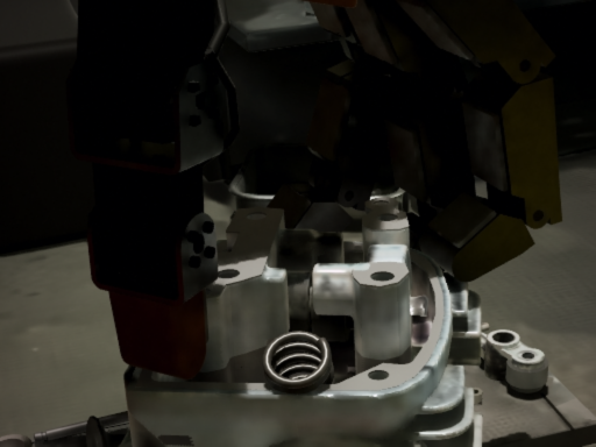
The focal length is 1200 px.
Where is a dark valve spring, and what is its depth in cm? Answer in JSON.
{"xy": [269, 363], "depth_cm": 39.4}
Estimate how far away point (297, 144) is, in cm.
172.4
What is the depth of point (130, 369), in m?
0.431
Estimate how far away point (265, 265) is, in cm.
42.4
